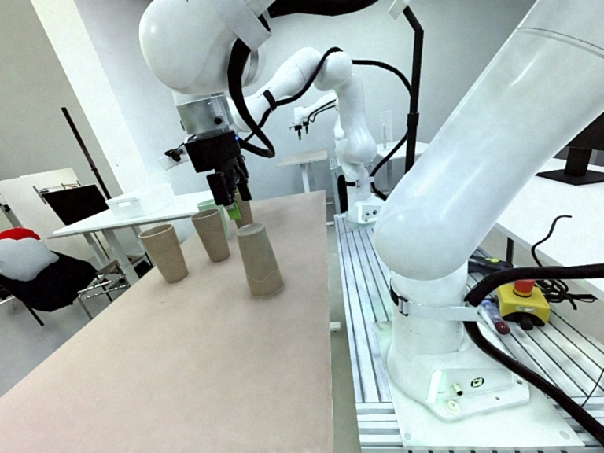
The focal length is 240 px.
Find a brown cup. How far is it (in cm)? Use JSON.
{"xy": [265, 259], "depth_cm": 53.5}
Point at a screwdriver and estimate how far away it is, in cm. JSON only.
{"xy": [491, 311], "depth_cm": 54.8}
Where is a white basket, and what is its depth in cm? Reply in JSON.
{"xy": [142, 201], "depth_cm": 150.6}
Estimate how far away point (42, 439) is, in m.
0.349
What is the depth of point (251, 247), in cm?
51.7
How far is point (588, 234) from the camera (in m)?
0.586
